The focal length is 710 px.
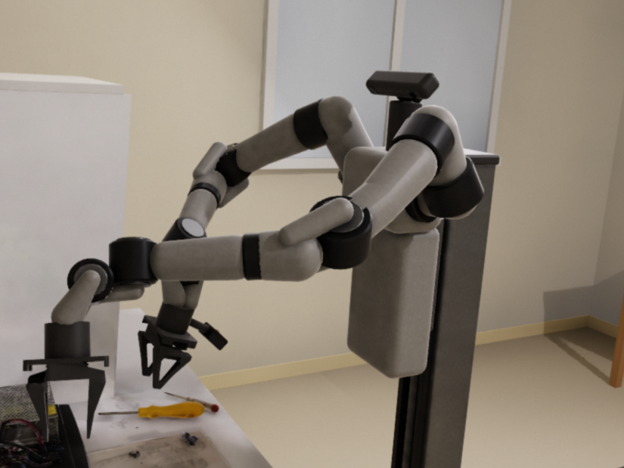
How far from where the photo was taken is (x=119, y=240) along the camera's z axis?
92.5 centimetres

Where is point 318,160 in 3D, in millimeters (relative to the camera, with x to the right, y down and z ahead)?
(25, -308, 2965)

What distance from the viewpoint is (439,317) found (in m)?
1.36

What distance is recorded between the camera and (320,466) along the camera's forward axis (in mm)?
2486

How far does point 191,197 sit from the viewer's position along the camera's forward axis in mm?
1350

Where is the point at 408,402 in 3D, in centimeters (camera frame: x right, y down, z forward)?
(19.7, 34.3, 143.8)

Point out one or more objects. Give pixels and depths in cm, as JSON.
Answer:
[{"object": "large yellow screwdriver", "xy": [199, 409], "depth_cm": 125.6}]

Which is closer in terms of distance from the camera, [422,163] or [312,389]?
[422,163]

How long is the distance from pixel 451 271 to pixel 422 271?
0.336ft

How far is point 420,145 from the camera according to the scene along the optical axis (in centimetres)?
104.7

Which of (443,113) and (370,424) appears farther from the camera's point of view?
(370,424)

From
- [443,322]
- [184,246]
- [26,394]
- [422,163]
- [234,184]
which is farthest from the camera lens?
[234,184]

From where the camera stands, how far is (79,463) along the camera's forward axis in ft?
3.36

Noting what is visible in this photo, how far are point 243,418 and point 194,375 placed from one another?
4.675ft

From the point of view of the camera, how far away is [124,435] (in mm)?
1192

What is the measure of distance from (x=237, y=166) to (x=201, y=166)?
2.97 inches

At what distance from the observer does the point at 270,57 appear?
2.79 m

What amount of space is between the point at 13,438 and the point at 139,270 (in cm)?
35.7
